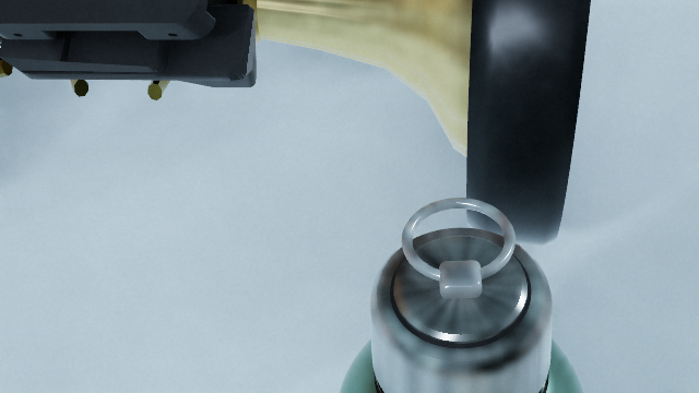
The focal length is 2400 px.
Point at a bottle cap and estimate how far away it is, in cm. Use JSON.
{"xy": [441, 336], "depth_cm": 56.6}
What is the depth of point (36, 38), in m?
0.637
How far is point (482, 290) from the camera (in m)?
0.573
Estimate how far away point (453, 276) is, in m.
0.570
